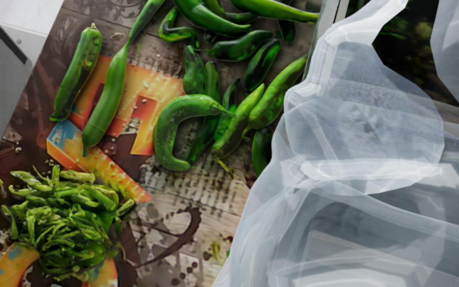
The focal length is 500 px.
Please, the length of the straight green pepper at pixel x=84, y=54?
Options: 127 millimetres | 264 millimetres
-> 127 millimetres
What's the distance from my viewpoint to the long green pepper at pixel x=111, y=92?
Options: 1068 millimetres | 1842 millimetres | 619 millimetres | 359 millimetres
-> 619 millimetres
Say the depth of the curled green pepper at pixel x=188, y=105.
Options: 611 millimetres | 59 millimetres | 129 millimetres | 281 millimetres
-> 611 millimetres
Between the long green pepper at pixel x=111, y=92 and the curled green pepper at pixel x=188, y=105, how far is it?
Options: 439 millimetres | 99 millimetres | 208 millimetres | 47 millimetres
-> 99 millimetres
